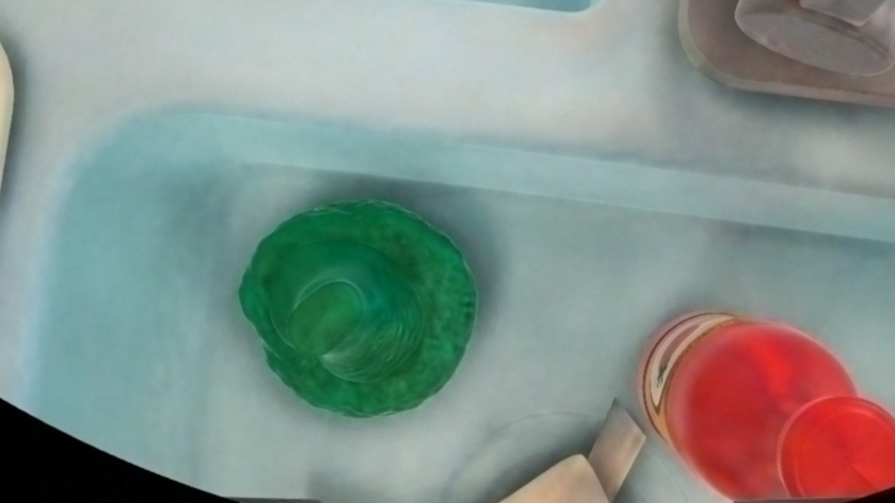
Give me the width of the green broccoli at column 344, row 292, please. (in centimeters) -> I'd estimate 4.7 centimeters.
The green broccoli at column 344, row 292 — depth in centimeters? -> That's 19.9 centimeters.
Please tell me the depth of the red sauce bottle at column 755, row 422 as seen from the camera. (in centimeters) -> Maybe 16.5 centimeters.
